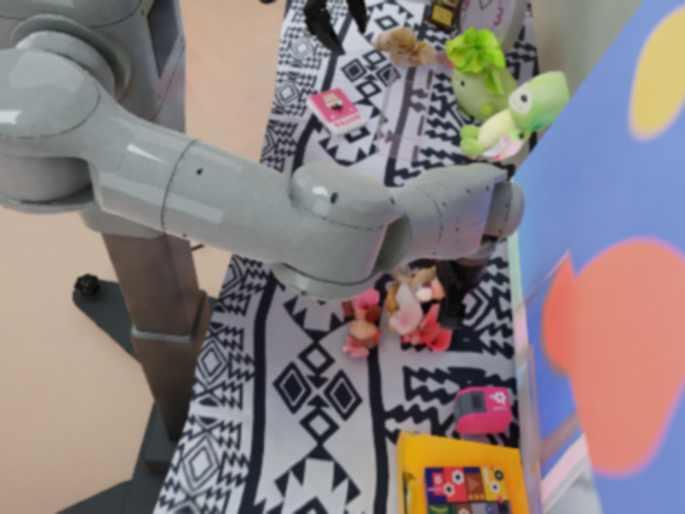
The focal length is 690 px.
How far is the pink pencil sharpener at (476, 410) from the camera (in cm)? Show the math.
Actual size ≈ 8.6 cm
Edge pixels: (453, 410), (510, 410)
Size in pixels = 510 − 453 = 57 px
Depth = focal length × actual size ÷ size in pixels = 690 × 8.6 ÷ 57 = 104.1 cm
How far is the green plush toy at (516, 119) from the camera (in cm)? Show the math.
Actual size ≈ 23.7 cm
Edge pixels: (466, 155), (566, 85)
Size in pixels = √((566 − 466)² + (155 − 85)²) = 122 px
Depth = focal length × actual size ÷ size in pixels = 690 × 23.7 ÷ 122 = 134.0 cm
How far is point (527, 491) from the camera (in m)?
1.014
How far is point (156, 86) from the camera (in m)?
0.777
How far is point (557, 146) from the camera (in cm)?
121.0
